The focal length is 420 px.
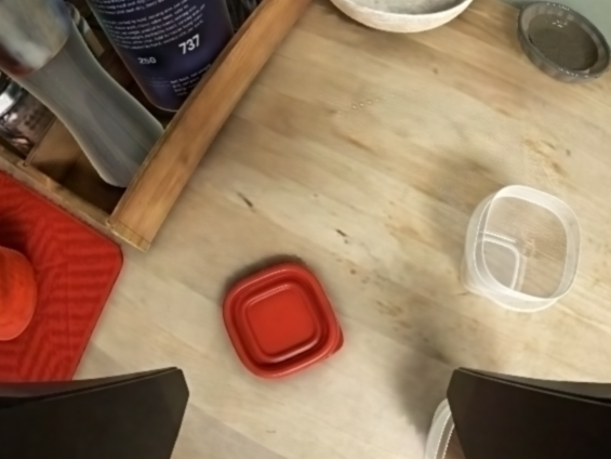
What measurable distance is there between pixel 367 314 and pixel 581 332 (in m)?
0.159

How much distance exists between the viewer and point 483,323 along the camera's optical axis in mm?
255

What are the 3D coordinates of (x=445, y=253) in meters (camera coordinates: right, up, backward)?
(0.094, -0.017, -0.270)

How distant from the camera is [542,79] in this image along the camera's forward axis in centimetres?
30.9

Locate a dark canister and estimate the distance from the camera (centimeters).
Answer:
[163, 8], 20.2 centimeters

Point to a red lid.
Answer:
(296, 307)

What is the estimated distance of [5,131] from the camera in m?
0.241

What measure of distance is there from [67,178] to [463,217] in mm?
300

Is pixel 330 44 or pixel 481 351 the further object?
pixel 330 44

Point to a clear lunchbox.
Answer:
(532, 248)

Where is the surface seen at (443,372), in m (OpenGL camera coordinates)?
(0.088, -0.093, -0.248)

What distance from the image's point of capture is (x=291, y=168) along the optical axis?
0.293 meters

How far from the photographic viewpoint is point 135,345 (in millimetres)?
261

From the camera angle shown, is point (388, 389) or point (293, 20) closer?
point (388, 389)

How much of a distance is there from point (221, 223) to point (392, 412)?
16.9 centimetres

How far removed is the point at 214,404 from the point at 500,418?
0.213m

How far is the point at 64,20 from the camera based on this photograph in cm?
15.9

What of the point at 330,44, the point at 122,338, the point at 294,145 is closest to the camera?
the point at 122,338

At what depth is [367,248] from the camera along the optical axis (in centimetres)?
27.4

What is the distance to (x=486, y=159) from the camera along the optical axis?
289 millimetres
